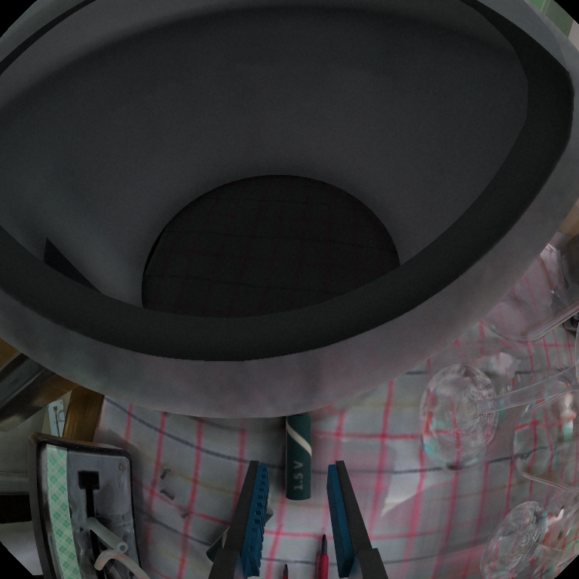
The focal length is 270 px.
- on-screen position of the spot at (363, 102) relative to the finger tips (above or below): above
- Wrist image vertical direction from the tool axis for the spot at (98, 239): up
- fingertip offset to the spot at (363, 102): right by 5 cm, then up by 21 cm, then forward by 8 cm
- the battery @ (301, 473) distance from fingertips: 2 cm
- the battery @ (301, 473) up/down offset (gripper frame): down by 1 cm
